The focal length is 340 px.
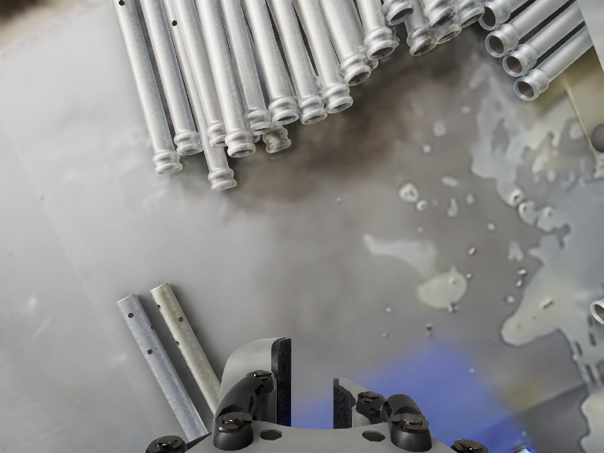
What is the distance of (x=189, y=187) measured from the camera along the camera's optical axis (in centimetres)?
20.4

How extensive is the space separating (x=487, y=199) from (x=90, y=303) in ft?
0.825

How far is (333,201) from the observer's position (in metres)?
0.205

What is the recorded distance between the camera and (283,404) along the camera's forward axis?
13.9 centimetres

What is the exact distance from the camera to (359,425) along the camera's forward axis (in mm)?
112

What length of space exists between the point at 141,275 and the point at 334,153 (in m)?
0.140

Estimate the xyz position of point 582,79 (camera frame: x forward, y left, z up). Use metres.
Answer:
(0.200, -0.165, 0.086)

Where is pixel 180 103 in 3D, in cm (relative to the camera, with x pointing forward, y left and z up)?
(18.8, 6.7, 6.8)

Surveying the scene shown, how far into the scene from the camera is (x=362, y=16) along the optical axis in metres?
0.175

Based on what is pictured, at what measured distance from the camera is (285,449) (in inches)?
3.11

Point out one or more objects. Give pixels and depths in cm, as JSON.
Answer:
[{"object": "rod", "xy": [259, 112], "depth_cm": 17.5}]

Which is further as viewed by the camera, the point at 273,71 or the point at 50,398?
the point at 50,398

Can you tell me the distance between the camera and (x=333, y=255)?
0.208 metres

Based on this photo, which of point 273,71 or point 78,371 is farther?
point 78,371

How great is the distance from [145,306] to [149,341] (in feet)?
0.073

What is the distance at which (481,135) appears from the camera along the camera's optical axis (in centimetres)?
20.2

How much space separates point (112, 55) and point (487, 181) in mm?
233
